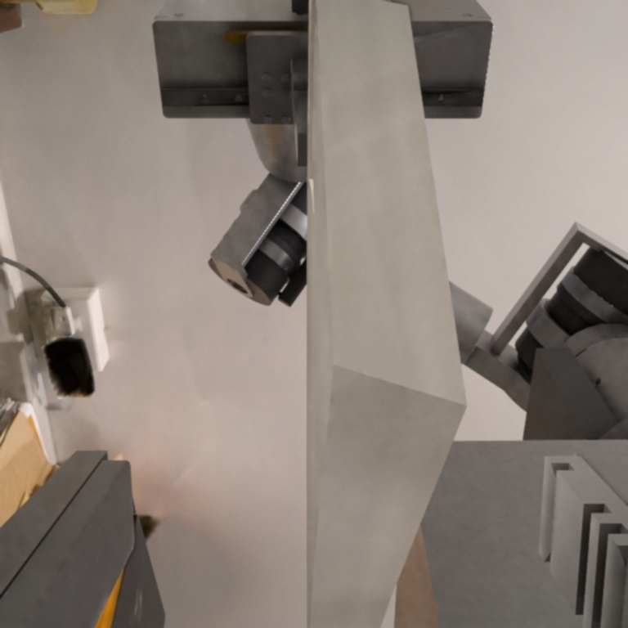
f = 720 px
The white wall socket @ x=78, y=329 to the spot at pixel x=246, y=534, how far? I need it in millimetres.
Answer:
493 mm
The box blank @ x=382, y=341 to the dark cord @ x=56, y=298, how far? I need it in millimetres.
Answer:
1021 mm
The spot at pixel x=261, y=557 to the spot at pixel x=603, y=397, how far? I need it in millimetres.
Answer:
924 mm
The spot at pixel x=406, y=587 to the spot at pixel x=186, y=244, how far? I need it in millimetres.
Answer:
720 mm
